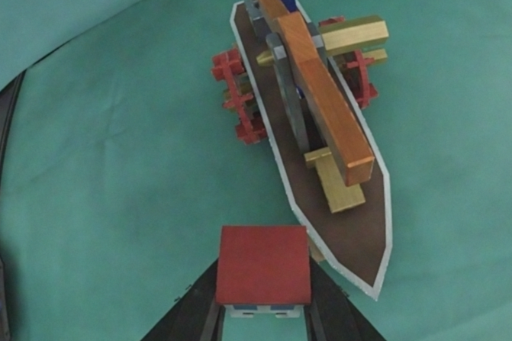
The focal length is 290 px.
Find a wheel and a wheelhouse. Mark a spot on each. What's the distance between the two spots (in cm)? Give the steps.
Wheel: pixel (236, 101), depth ≈ 15.6 cm
Wheelhouse: pixel (276, 269), depth ≈ 10.1 cm
Gap in the image plane ≈ 8.7 cm
Depth gap = 15.6 - 10.1 = 5.5 cm
Straight-line distance = √(gap in the image plane² + depth gap²) = √(8.7² + 5.5²) = 10.3 cm
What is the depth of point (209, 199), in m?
0.22
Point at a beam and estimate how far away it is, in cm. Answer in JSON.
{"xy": [339, 127], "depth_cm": 7.3}
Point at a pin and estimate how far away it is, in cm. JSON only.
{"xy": [372, 28], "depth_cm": 8.6}
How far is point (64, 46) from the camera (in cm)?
32.8
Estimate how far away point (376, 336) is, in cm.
7.4
